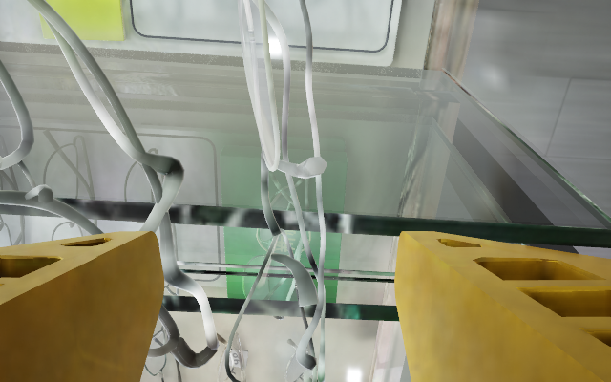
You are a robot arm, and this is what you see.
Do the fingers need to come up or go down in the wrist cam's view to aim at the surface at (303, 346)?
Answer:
Down
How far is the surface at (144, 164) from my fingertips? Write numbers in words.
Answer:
Five centimetres
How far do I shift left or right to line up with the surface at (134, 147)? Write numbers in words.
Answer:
Left by four centimetres
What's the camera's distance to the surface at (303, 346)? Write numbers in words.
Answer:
Thirteen centimetres
